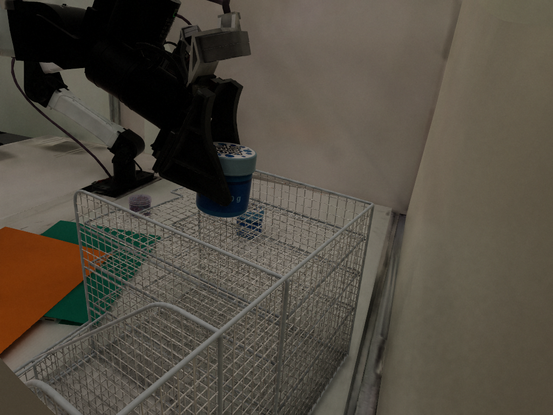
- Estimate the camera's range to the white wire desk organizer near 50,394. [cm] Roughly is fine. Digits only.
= 21
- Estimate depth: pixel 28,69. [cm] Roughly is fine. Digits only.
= 102
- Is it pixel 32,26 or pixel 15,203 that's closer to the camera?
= pixel 32,26
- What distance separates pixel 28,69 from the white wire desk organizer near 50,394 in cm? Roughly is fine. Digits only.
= 106
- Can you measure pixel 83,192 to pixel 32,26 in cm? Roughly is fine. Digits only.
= 18
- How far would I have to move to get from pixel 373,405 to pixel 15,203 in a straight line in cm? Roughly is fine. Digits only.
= 95
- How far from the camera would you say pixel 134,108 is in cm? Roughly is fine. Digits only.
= 43
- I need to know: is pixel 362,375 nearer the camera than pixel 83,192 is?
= Nope
